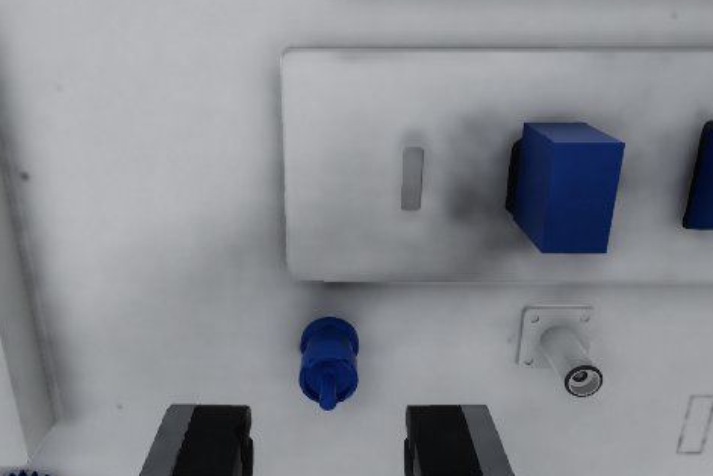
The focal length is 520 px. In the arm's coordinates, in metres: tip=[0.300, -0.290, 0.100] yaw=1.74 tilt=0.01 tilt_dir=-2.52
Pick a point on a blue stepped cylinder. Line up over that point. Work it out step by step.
Blue stepped cylinder: pixel (326, 338)
Spot straight below the gripper: (330, 365)
Error right in the image ≈ -0.002 m
Error up in the image ≈ 0.002 m
Image right, in the arm's axes = (cos(yaw), sin(yaw)) = (cos(1.74), sin(1.74)) = (-0.168, 0.986)
Image up, in the arm's axes = (-sin(yaw), cos(yaw)) = (-0.986, -0.168)
Move = error right × image right + error up × image up = -0.002 × (-0.168, 0.986) + 0.002 × (-0.986, -0.168) = (-0.002, -0.002) m
New position = tip + move = (0.300, -0.290) + (-0.002, -0.002) = (0.298, -0.292) m
Length of the move = √((-0.002)² + (-0.002)²) = 0.003 m
Lined up before moving (within 0.02 m)? 0.003 < 0.02, so yes
